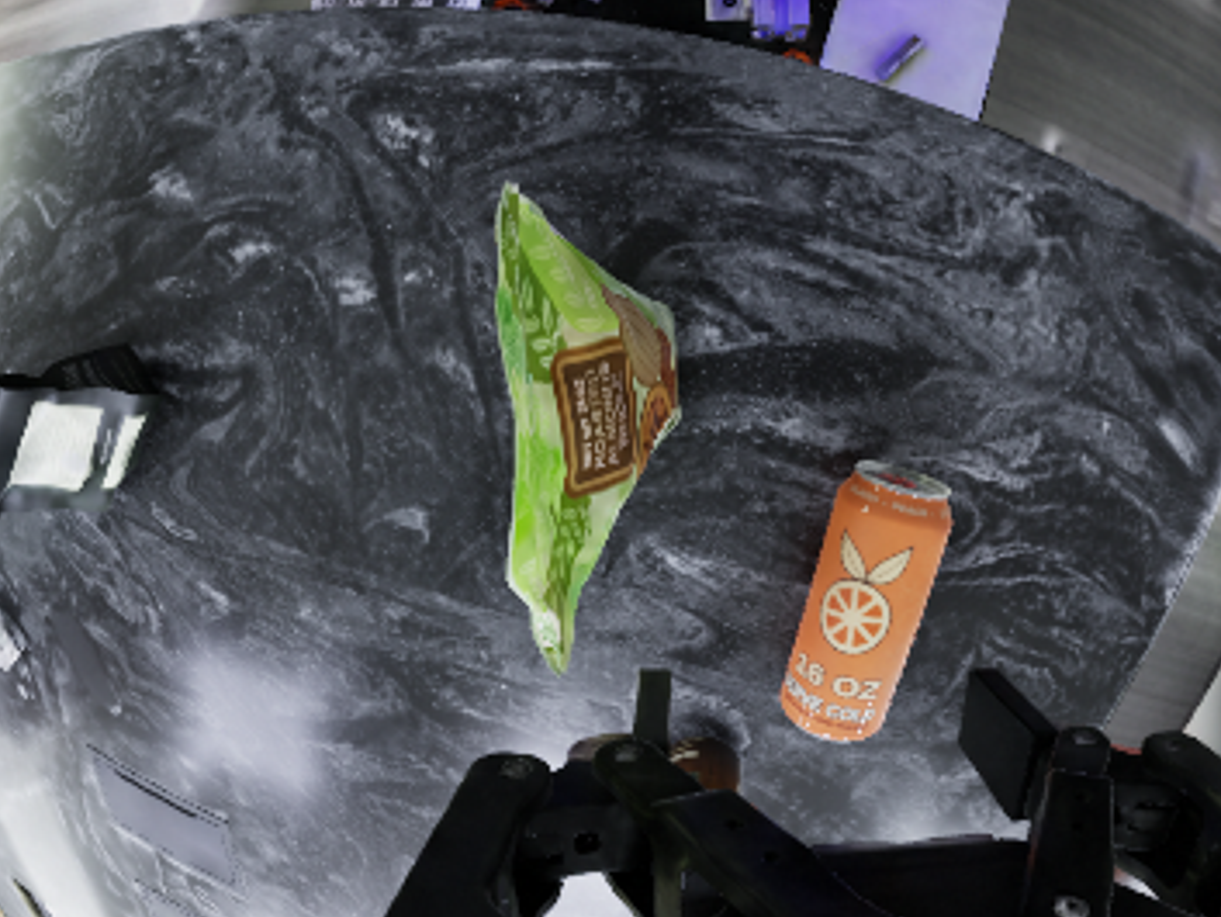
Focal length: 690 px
Measure the orange can at x=883, y=572 for me, longest side.
0.159 m
Does the black packet at x=91, y=430 or the table flap lid at x=191, y=846 sit farther from the camera?
The table flap lid
I'm about to grab the orange can at x=883, y=572. How wide is it?
0.062 m
